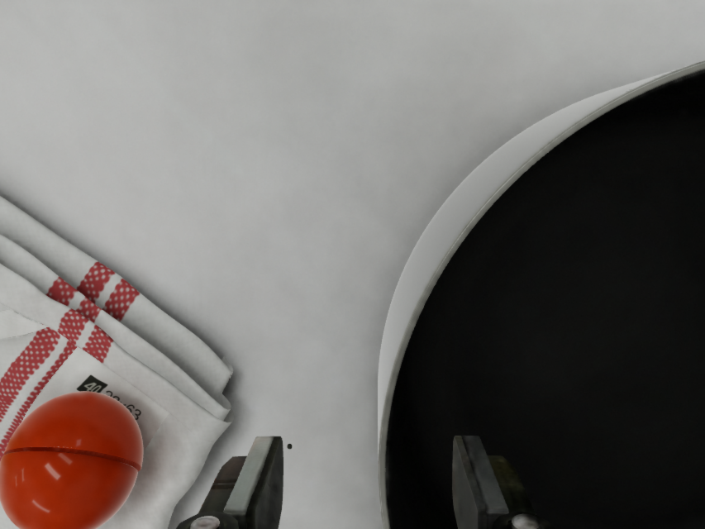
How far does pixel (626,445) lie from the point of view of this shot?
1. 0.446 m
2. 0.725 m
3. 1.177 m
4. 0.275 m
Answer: 4. 0.275 m
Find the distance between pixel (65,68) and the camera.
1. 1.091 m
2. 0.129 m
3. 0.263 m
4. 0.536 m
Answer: 3. 0.263 m
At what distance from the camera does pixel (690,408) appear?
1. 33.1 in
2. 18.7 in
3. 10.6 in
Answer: 3. 10.6 in
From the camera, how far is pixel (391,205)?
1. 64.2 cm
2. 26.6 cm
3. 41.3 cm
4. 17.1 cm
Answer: 2. 26.6 cm
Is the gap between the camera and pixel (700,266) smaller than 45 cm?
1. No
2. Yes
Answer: 2. Yes
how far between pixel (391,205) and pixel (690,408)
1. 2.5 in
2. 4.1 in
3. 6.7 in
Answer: 3. 6.7 in
